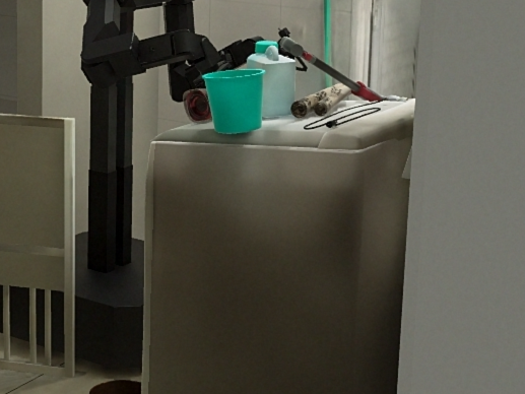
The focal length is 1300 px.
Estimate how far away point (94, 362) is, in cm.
418.0
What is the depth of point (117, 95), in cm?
436.7
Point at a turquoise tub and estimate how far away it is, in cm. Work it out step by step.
Position in the image: (225, 88)
Edges: (209, 101), (262, 101)
Apparent size = 262 - 209 = 53 px
Actual size ~ 13.9 cm
Depth = focal length * actual size / apparent size = 1300 * 13.9 / 53 = 340.9 cm
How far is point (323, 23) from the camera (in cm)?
489.4
